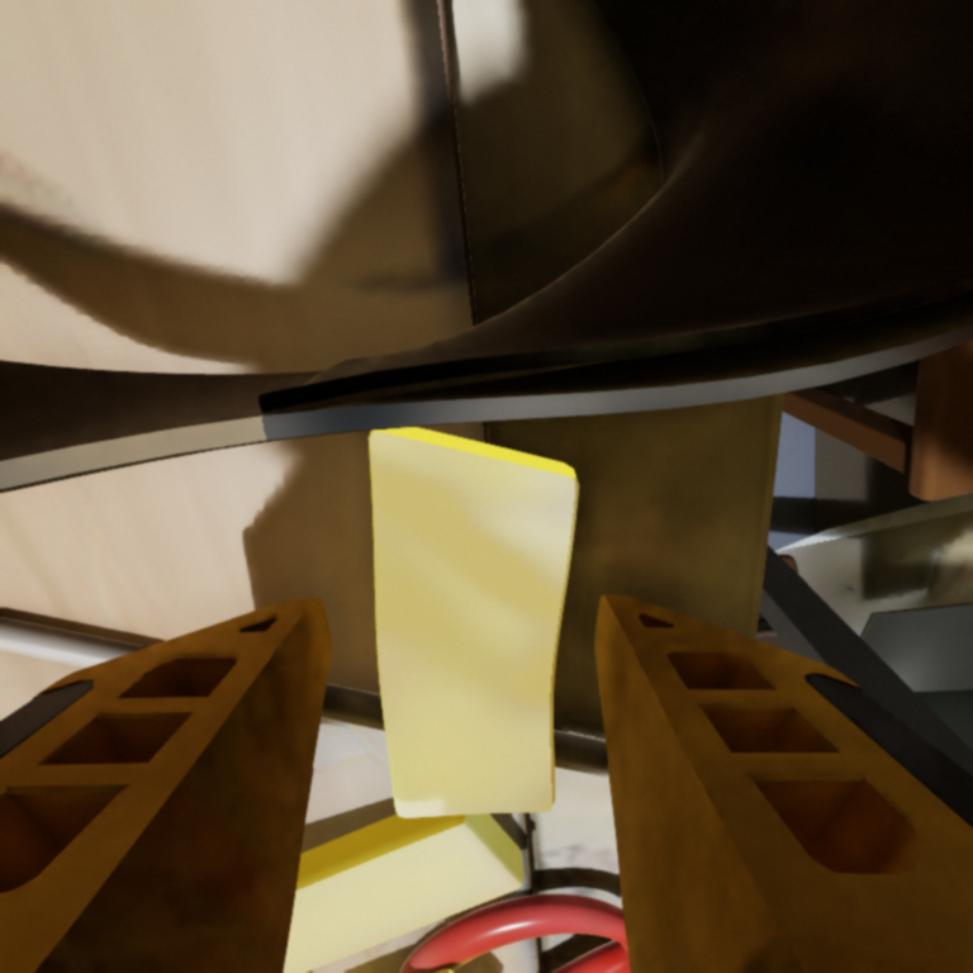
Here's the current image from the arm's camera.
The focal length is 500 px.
Figure out whether point (694, 507) lies left or right of the hand.
right
Would you need to slide right to line up with point (635, 172)?
Yes
Please estimate how far point (635, 172) lies ahead of the gripper tips along its pointing axis. (in centimetres) Just the number.
1.8
How far are you from point (494, 180)? Measure from the fingertips. (in centimetres) Just the number.
7.1
Along the line the hand is pointing, how far ahead of the fingertips does point (694, 507) lie (centimetres)? Just the number.
1.0
